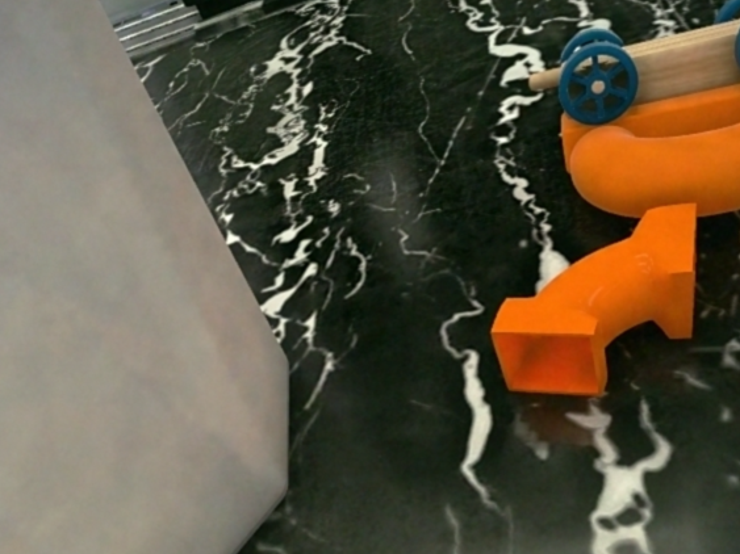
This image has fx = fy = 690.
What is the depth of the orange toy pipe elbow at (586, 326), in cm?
21.5
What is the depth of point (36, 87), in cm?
13.5
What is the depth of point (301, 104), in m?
0.428
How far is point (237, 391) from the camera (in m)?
0.209
